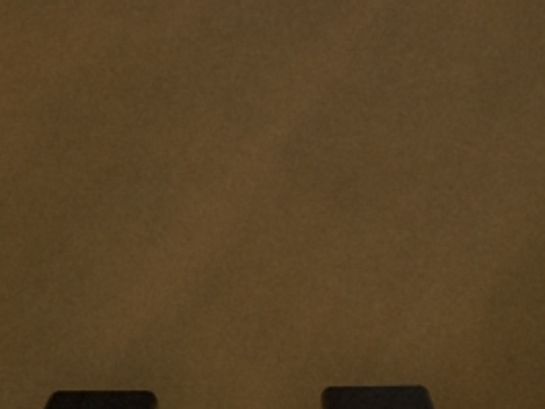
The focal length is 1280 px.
Operator: Estimate the true distance between pixel (266, 21) and pixel (186, 179). Report lengths in cm. A rough figure will do.
Robot: 2
Operator: What's the camera's distance to pixel (99, 27)? Report lengths in cm. A rough figure will do.
Robot: 14
Operator: camera to pixel (521, 231) distance pls
Report lengths in cm. A rough figure will do.
Robot: 14
Operator: Is pixel (58, 126) more than 11 cm from where the picture was taken? Write 1 for yes and 0 for no.
Robot: 1
Operator: Quick sanity check: pixel (266, 21) more than 20 cm out from the camera? Write 1 for yes and 0 for no.
Robot: 0
Operator: How far is pixel (73, 27) from where the picture was taken? Report lengths in cm. A rough figure will do.
Robot: 14
